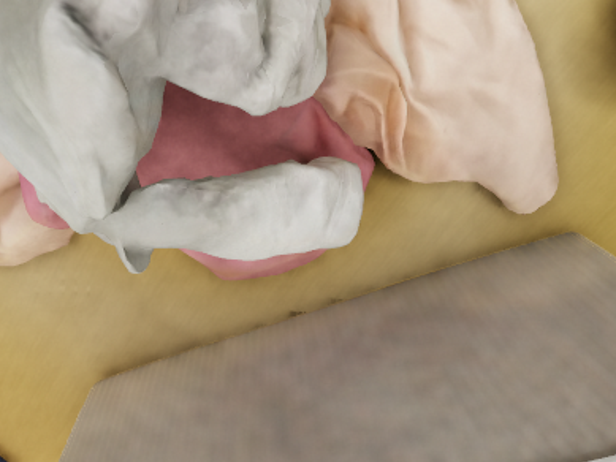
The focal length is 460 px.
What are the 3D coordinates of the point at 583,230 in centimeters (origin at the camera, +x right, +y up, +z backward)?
(17.6, 0.0, -32.4)

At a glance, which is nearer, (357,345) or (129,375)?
(357,345)

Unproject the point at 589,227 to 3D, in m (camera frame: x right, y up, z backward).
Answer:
(0.180, 0.002, -0.323)

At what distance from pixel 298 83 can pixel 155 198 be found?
2.79 inches

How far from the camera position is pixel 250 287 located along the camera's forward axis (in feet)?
1.03

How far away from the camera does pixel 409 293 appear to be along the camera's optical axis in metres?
0.31

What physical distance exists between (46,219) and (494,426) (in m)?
0.24

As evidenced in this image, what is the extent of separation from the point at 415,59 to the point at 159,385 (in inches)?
9.87

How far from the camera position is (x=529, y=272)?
29.4 centimetres

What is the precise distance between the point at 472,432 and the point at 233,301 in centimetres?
16.9

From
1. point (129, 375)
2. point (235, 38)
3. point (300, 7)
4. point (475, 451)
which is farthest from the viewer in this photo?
point (129, 375)

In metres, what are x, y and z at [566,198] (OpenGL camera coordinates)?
(0.160, 0.020, -0.312)

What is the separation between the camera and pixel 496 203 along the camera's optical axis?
30.8 cm

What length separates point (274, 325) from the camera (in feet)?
1.05

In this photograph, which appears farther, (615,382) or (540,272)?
(540,272)

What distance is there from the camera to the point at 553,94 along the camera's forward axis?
281mm

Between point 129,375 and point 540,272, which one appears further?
point 129,375

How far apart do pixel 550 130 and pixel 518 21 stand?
2.49 inches

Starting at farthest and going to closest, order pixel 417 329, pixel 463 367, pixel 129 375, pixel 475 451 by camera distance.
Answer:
pixel 129 375 > pixel 417 329 > pixel 463 367 > pixel 475 451

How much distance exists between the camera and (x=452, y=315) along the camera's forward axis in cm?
27.8

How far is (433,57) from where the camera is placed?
246 millimetres

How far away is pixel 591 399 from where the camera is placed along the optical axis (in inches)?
8.21

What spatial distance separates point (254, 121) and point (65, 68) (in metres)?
0.13
